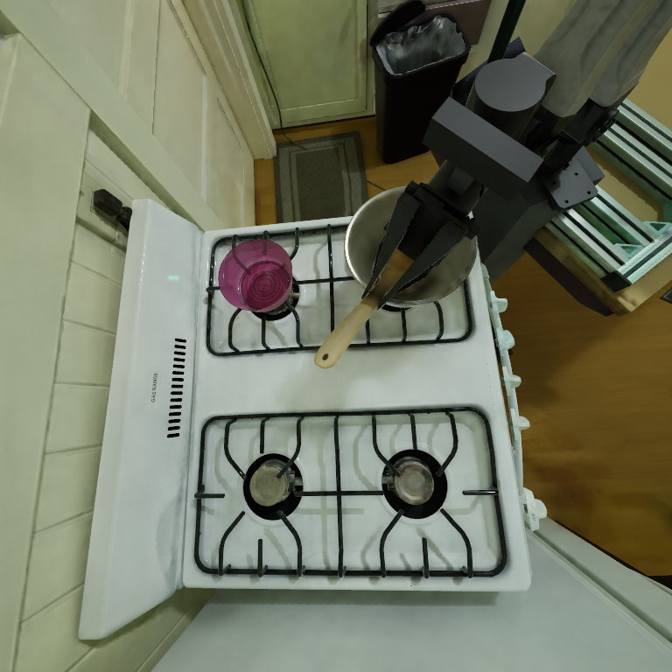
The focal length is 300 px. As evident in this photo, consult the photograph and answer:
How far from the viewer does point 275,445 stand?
20.15 inches

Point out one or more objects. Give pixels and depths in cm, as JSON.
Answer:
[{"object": "waste bin", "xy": [432, 44], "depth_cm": 126.0}, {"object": "pink bowl", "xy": [268, 263], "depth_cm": 52.5}, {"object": "burner grate", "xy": [302, 348], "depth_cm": 51.5}]

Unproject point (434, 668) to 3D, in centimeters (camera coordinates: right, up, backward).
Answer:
(11.7, -39.6, -36.0)

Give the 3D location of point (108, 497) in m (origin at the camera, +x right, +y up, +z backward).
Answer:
(-0.297, -0.211, -0.395)

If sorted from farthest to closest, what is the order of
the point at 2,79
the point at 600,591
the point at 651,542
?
the point at 651,542
the point at 600,591
the point at 2,79

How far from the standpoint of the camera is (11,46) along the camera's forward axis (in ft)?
1.144

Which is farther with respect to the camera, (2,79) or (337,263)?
(337,263)

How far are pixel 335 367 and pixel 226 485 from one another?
0.269 meters

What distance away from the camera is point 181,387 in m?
0.495

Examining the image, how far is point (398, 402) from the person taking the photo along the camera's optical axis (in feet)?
1.581

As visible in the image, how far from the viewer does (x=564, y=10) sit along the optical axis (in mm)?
1265

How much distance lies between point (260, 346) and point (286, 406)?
124mm

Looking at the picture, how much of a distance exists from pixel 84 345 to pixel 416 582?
1.877 feet

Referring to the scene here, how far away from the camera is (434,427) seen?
49.2 cm

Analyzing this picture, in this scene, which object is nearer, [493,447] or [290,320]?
[493,447]

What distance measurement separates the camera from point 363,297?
35.6cm

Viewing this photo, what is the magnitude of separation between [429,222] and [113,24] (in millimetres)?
966

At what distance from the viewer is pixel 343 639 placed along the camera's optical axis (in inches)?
16.29
